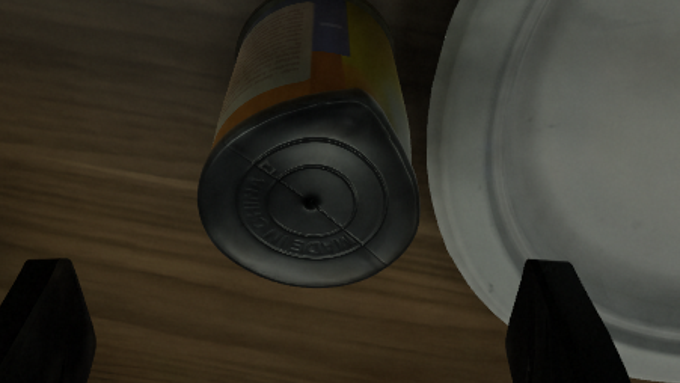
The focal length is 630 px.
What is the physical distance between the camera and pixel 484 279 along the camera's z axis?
0.637 feet

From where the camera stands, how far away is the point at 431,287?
0.747ft

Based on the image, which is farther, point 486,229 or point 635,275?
point 635,275

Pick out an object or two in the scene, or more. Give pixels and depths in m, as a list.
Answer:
- food can (332,166): 0.120 m

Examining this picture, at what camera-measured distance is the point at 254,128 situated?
11.2cm

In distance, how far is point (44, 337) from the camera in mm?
89

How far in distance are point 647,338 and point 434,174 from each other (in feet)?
0.35

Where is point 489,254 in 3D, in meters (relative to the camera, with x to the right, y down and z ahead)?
(0.044, 0.019, 0.189)

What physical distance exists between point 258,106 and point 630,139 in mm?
124

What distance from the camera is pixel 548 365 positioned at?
3.50 inches

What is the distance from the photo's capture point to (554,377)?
8.7 centimetres

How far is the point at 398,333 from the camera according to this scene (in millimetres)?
243

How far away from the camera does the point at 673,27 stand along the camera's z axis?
16.8cm

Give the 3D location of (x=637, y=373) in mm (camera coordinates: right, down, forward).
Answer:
(103, 63, 222)

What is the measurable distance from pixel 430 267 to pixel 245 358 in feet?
0.28

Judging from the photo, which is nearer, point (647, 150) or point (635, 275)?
point (647, 150)

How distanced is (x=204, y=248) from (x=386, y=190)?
11.1 cm

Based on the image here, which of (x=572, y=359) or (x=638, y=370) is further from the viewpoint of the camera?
(x=638, y=370)
